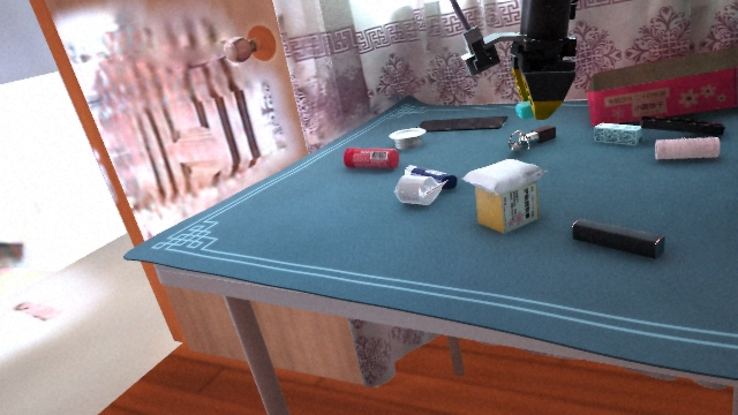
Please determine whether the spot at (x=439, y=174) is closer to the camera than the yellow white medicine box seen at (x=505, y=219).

No

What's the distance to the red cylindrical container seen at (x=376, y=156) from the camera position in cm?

84.0 cm

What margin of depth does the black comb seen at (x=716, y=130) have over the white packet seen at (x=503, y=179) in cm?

18.1 cm

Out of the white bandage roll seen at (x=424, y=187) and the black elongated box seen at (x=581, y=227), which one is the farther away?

The white bandage roll

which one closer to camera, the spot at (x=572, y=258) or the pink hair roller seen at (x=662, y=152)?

The spot at (x=572, y=258)

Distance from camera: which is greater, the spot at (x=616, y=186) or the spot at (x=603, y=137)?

The spot at (x=603, y=137)

